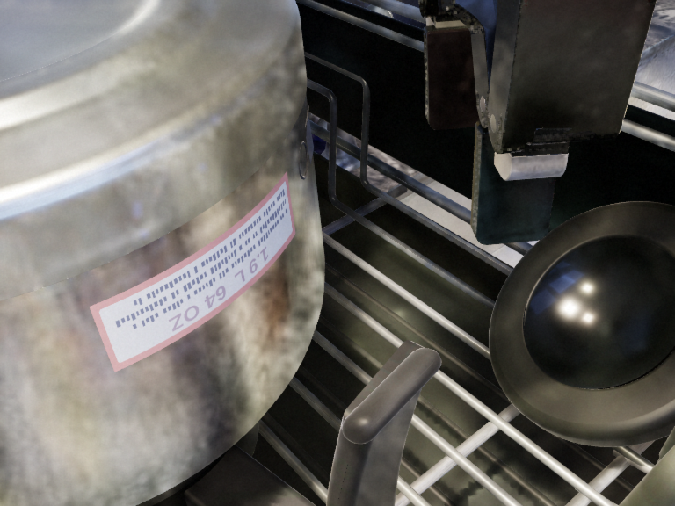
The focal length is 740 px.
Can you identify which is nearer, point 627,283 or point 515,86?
point 515,86

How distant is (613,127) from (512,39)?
0.112 ft

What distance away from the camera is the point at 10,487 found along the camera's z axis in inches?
6.43

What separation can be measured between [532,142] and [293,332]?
8.0 cm

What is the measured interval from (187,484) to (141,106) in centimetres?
13.8

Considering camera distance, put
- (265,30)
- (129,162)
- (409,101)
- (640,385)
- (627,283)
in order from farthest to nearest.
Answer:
1. (409,101)
2. (627,283)
3. (640,385)
4. (265,30)
5. (129,162)

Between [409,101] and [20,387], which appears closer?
[20,387]

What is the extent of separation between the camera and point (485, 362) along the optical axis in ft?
1.196

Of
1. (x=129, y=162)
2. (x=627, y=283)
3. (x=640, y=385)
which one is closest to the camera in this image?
(x=129, y=162)

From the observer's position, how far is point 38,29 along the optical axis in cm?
17.2

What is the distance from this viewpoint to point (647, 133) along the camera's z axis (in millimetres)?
261

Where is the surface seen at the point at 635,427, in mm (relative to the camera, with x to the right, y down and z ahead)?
(94, 55, 233)

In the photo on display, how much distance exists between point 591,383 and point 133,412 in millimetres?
160

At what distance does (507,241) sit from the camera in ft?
0.694

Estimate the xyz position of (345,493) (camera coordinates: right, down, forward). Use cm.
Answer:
(0.2, 5.0, 15.5)

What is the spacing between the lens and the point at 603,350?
0.267 m

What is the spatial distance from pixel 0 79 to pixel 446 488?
238 mm

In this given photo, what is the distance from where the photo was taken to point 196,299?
159 mm

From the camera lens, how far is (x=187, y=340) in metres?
0.163

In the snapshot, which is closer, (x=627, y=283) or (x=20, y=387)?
(x=20, y=387)

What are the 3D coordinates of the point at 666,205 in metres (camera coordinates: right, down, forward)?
(0.117, -0.017, 0.264)

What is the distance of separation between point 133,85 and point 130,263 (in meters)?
0.035

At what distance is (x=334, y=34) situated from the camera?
0.385 m
